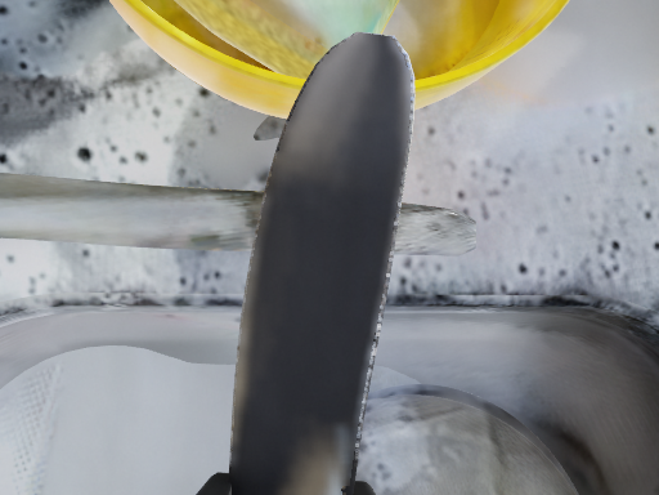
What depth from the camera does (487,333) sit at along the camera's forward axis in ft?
1.024

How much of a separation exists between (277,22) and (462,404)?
0.212m

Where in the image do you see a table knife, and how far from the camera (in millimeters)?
[314,290], 86 millimeters

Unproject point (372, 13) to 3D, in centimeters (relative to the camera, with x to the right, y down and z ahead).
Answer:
(1.0, -5.6, 17.1)

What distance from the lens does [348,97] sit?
0.077 m

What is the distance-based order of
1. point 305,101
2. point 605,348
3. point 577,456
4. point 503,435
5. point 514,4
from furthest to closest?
1. point 577,456
2. point 503,435
3. point 605,348
4. point 514,4
5. point 305,101

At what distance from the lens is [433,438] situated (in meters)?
0.301

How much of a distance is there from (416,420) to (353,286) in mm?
234

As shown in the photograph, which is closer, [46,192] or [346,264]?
[346,264]

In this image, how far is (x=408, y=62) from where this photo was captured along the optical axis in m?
0.075

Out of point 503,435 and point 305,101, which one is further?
point 503,435

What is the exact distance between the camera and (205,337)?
0.981ft

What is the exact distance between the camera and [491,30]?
210mm

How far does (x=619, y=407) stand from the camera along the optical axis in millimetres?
313

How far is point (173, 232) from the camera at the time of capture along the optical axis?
8.70 inches

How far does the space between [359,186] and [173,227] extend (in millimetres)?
149

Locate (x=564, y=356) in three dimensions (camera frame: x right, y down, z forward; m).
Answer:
(0.104, 0.048, 0.318)

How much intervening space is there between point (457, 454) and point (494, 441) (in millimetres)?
20
